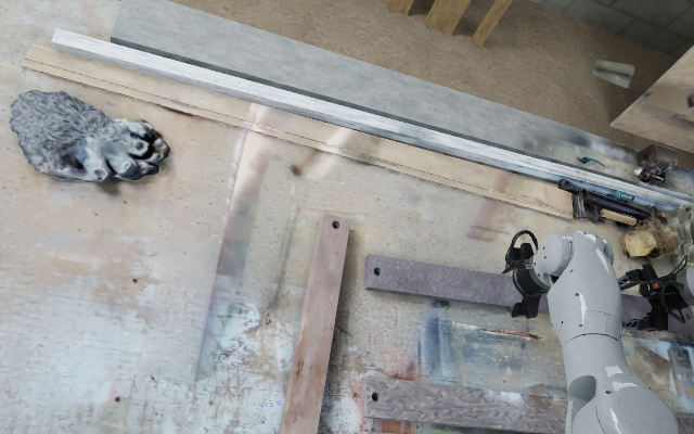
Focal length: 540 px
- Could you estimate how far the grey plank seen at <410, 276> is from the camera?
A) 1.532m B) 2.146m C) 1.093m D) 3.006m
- C)
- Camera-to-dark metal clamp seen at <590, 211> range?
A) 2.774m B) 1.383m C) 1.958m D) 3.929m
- B)
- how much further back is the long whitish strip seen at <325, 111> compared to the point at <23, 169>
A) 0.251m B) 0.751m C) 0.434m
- A)
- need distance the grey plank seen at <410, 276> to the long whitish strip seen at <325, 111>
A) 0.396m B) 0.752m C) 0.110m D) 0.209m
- A)
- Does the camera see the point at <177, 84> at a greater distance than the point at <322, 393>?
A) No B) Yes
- B)
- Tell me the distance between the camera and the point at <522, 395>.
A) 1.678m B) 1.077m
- B)
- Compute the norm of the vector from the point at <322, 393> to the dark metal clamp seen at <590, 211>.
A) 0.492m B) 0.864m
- B)
